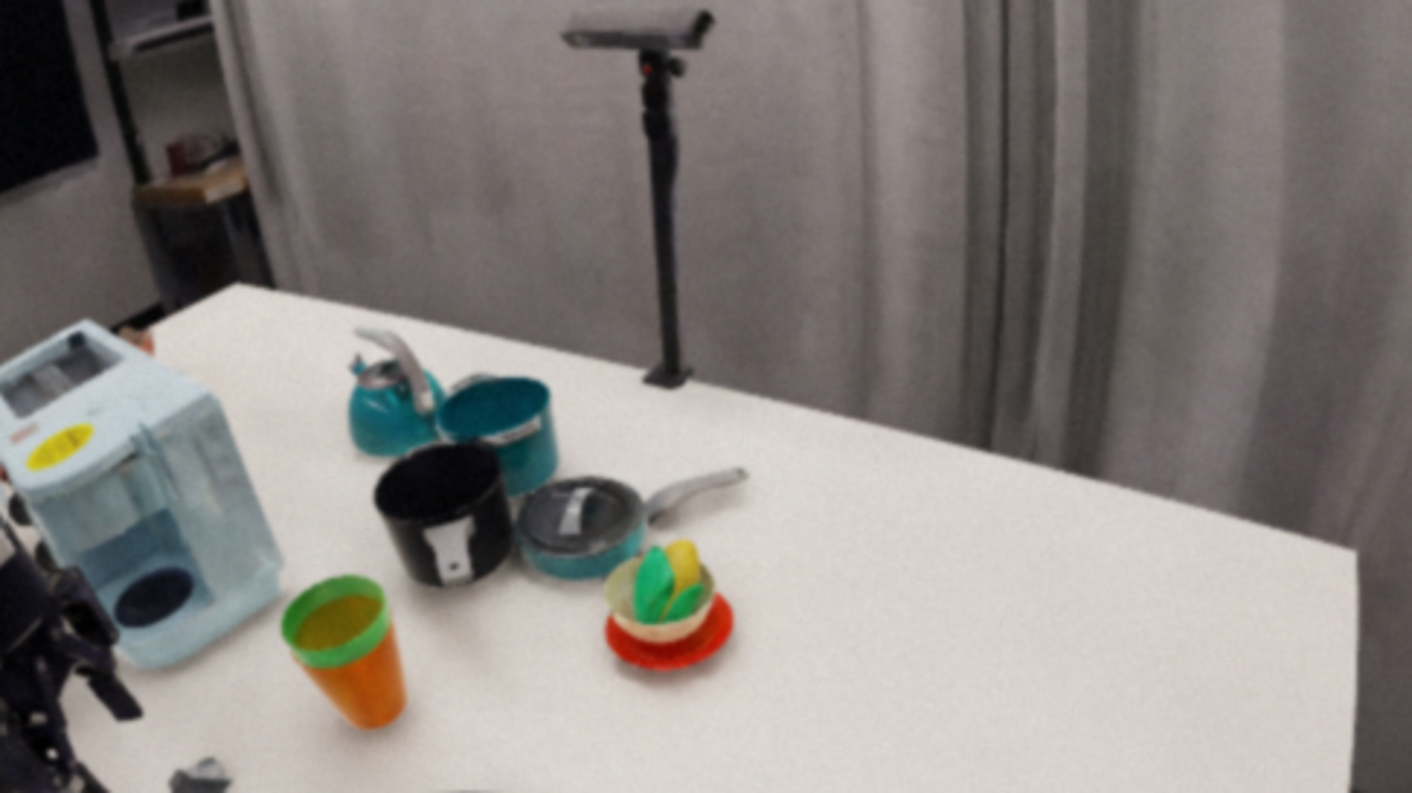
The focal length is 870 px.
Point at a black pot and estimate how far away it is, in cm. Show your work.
Position in the image: (443, 524)
Opposite edges: (386, 530), (507, 499)
Apparent size = √((507 − 386)² + (530 − 499)²) = 125 px
Physical size ≈ 10.4 cm
Distance from the camera = focal length × physical size ÷ apparent size = 870 × 10.4 ÷ 125 = 72.4 cm
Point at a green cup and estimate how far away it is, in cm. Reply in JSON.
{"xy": [326, 631], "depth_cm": 59.0}
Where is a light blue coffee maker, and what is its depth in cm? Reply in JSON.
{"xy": [111, 506], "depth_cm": 56.9}
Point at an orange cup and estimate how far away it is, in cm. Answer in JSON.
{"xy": [367, 681], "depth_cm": 54.7}
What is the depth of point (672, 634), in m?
0.601
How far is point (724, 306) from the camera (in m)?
1.507
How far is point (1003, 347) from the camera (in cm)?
118.1
